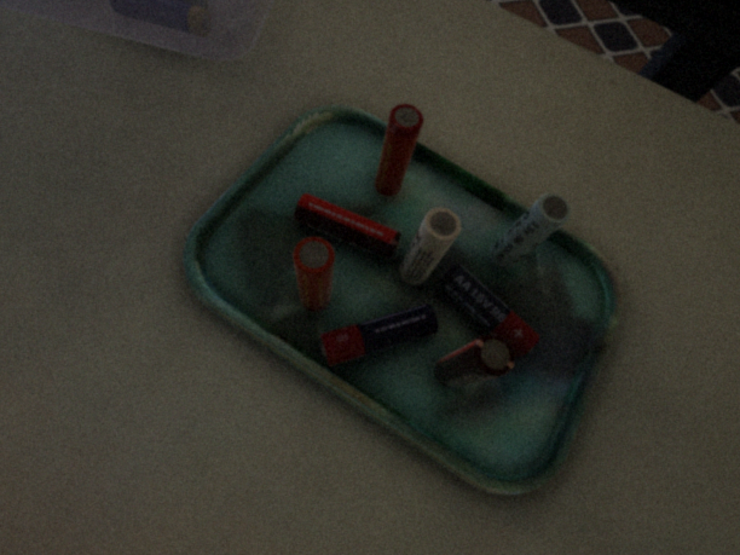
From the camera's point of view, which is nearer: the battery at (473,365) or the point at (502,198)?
The battery at (473,365) sits closer.
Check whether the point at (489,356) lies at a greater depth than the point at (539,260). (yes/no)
No.
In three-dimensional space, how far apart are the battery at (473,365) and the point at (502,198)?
Approximately 102 millimeters.
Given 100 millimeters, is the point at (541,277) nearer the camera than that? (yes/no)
No.
